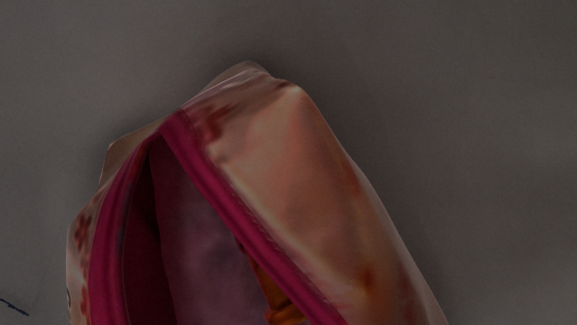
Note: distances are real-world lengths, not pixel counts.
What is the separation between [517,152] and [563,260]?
4.7 centimetres

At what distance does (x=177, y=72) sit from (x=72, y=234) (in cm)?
7.1

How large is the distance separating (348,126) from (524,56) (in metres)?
0.060

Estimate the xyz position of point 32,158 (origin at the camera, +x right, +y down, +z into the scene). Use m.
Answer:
(-0.086, -0.001, 0.247)

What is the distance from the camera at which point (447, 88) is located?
23.1 centimetres

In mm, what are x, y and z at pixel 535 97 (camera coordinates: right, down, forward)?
(79, -21, 231)

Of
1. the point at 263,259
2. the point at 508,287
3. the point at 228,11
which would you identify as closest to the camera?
the point at 263,259

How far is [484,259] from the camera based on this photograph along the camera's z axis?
25.7 cm

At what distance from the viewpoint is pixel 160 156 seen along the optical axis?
0.762 feet

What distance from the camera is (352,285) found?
0.532 ft

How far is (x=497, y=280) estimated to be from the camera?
10.25 inches

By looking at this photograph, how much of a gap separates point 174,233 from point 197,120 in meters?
0.061

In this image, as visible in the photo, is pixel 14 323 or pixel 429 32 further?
pixel 14 323

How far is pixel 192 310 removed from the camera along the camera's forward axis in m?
0.220

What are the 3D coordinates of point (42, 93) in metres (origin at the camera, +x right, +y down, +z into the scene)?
(-0.079, -0.022, 0.238)

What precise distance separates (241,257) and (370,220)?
0.195 ft

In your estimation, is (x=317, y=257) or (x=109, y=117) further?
(x=109, y=117)

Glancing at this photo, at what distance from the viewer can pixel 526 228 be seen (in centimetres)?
25.1

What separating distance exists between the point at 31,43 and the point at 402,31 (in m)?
0.116

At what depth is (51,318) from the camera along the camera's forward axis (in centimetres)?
27.4

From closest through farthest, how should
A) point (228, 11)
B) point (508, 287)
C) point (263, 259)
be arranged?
1. point (263, 259)
2. point (228, 11)
3. point (508, 287)

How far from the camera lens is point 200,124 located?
173mm

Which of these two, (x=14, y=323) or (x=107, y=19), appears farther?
(x=14, y=323)
